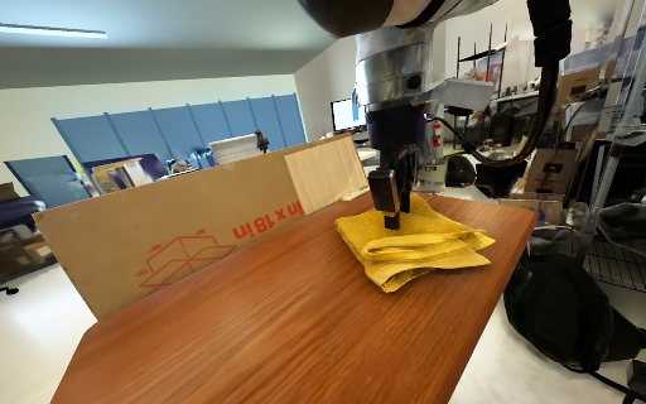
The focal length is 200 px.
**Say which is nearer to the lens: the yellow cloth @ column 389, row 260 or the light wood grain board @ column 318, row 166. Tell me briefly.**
That's the yellow cloth.

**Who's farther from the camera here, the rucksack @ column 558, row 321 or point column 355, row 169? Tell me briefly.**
The rucksack @ column 558, row 321, by depth.

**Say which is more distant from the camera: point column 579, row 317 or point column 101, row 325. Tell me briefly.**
Point column 579, row 317 sits farther back.

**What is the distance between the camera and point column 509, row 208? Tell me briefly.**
It's about 331mm away.

